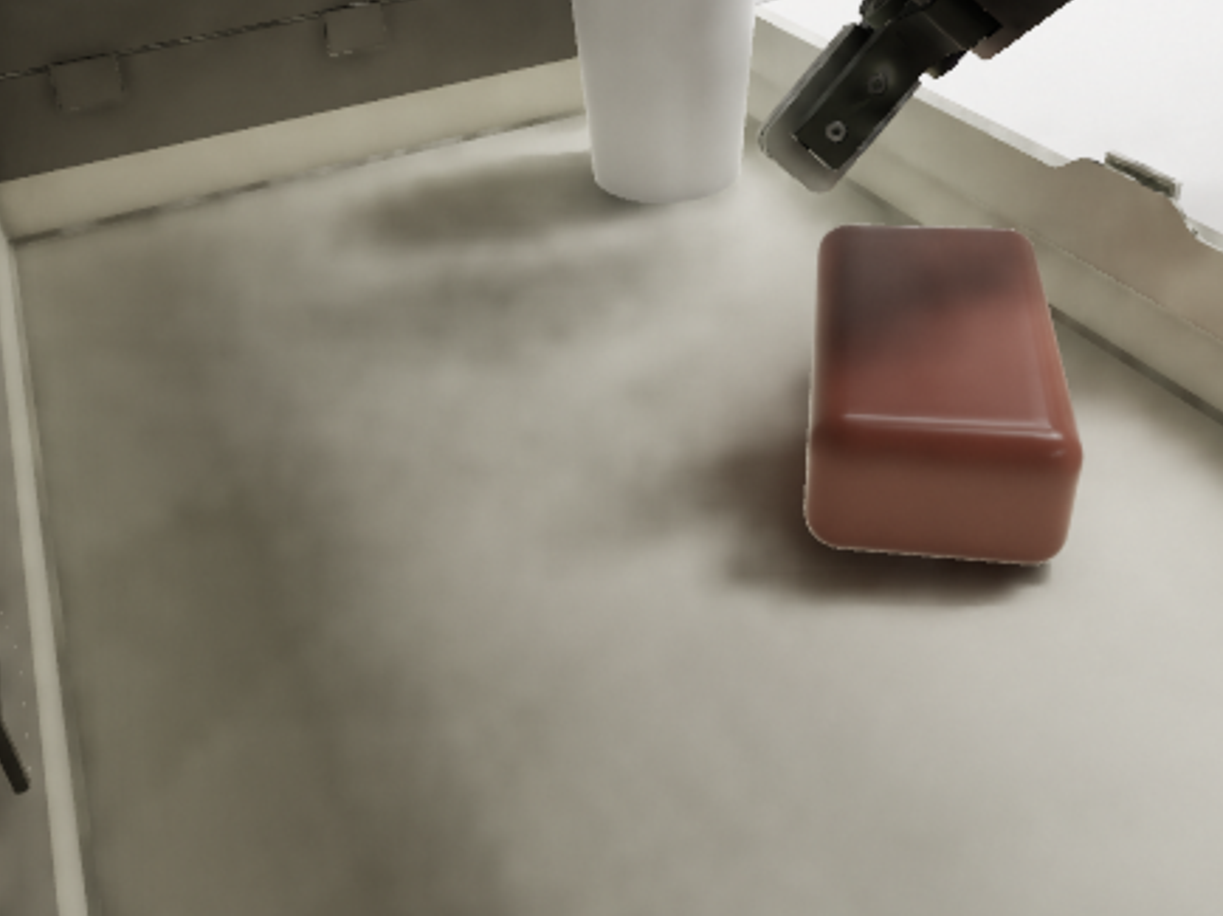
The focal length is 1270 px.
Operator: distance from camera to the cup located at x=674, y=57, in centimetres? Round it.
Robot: 40 cm.
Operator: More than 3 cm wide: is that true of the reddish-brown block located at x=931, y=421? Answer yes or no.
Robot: Yes.
